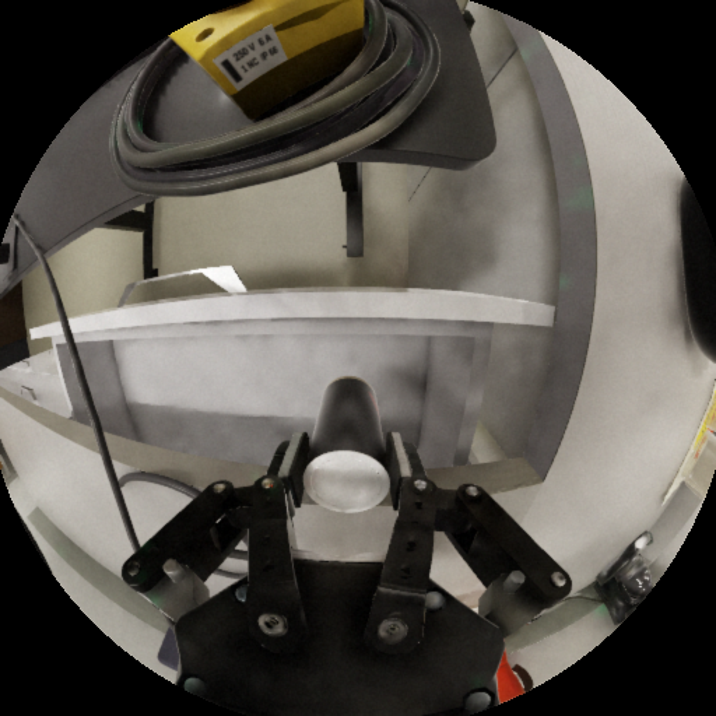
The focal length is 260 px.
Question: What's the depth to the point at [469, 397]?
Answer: 208 millimeters

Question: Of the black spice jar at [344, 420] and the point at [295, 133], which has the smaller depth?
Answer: the point at [295, 133]

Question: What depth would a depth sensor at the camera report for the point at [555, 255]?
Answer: 174 millimeters

